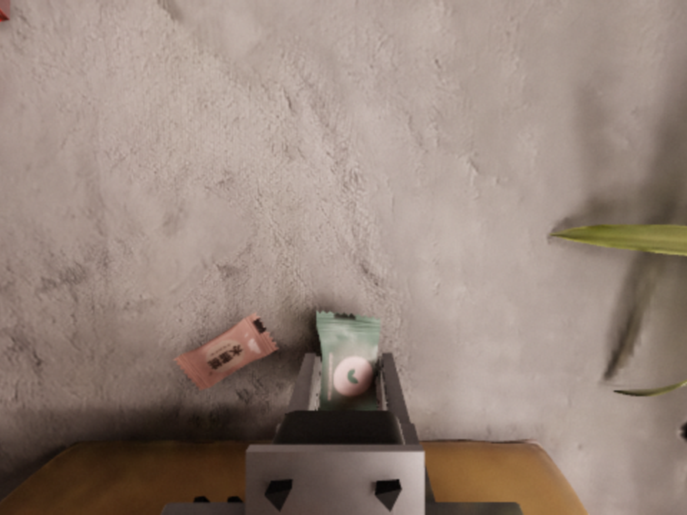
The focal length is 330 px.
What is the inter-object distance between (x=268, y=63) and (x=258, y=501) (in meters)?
0.159

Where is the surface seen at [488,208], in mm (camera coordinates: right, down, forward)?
(71, -24, 155)

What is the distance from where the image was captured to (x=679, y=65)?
14.0cm

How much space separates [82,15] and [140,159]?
2.49 inches

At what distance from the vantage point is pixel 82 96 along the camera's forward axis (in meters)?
0.155

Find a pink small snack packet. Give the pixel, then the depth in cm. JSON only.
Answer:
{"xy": [252, 341], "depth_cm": 17.0}

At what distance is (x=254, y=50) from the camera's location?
14.7cm

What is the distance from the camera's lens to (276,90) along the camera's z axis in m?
0.151

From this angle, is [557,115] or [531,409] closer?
[557,115]

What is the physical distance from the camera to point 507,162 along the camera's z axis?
5.95 inches

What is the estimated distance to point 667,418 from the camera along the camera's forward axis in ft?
0.563

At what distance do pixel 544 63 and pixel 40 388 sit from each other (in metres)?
0.298

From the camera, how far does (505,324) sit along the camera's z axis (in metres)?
0.165

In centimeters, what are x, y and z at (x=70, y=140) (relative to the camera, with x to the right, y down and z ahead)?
(-12.6, -5.4, 15.9)

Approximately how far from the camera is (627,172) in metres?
0.149

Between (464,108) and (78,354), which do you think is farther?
(78,354)

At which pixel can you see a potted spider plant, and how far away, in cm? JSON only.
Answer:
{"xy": [677, 235], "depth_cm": 12.4}

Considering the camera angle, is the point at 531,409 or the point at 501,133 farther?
the point at 531,409

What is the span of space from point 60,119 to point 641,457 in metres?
0.345
